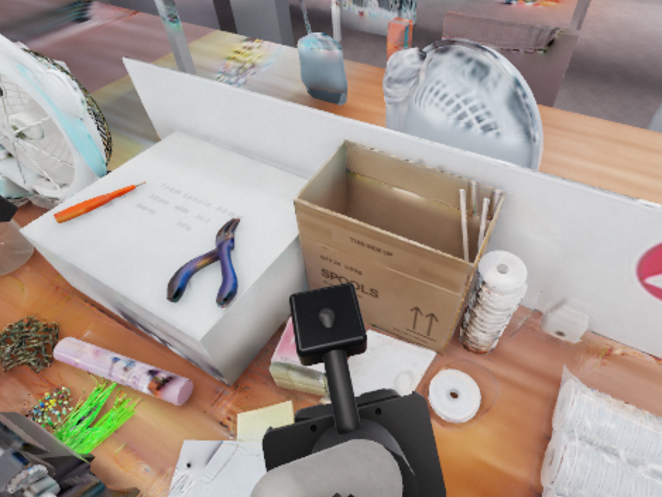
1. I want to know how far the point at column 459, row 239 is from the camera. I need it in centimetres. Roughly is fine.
Approx. 46 cm.
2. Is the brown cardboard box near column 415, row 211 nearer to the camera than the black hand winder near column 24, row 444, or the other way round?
The black hand winder.
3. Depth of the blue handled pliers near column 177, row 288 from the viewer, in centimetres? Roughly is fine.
Approx. 42 cm.
